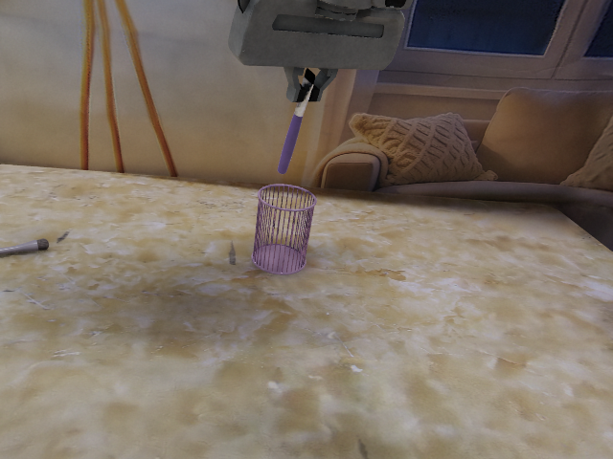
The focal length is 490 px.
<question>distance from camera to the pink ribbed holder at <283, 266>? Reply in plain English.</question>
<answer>Looking through the camera, the pink ribbed holder at <283, 266> is about 681 mm away.</answer>
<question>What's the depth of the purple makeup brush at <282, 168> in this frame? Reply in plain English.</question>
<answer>The purple makeup brush at <282, 168> appears at a camera distance of 640 mm.</answer>
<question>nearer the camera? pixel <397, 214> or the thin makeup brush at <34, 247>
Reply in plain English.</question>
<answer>Looking at pixel <397, 214> and the thin makeup brush at <34, 247>, what sits nearer the lens is the thin makeup brush at <34, 247>.</answer>
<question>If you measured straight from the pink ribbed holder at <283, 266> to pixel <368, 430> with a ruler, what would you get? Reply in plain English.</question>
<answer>Going straight from the pink ribbed holder at <283, 266> to pixel <368, 430> covers 274 mm.</answer>
